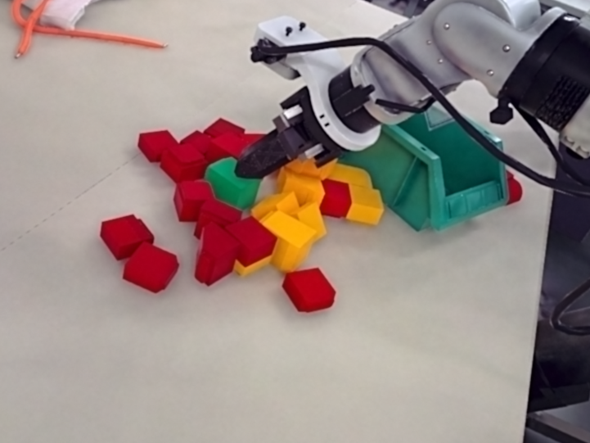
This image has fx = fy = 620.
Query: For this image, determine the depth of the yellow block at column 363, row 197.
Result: 608 mm.
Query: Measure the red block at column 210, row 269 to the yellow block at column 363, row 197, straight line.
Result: 193 mm.
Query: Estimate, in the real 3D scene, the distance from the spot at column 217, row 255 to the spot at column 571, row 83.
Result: 263 mm.
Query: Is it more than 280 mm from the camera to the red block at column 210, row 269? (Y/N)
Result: Y.
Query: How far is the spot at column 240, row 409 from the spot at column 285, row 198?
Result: 207 mm.
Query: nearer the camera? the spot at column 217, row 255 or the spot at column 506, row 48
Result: The spot at column 506, row 48.
